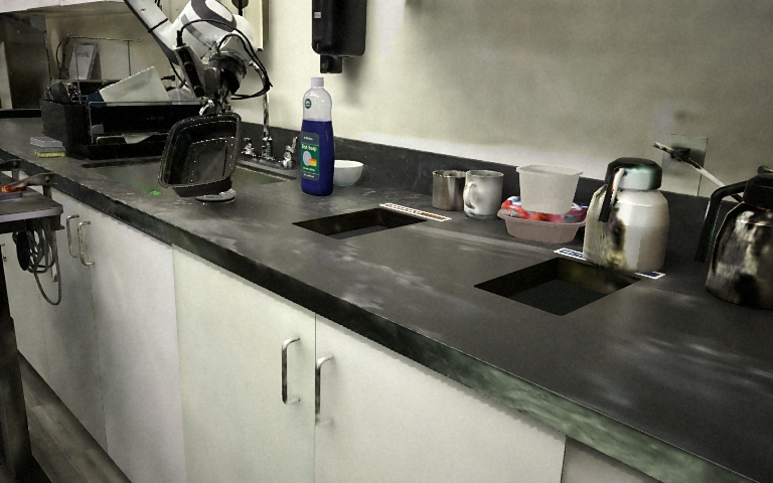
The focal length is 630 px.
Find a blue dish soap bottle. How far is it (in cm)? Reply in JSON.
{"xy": [313, 175], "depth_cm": 145.0}
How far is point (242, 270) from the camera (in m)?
1.017
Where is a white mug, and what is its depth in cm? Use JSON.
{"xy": [487, 206], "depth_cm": 127.6}
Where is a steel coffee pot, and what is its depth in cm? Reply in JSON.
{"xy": [624, 216], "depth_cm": 96.4}
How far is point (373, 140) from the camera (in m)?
1.640
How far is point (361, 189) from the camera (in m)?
1.557
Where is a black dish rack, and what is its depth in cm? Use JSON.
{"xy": [149, 121], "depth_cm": 191.2}
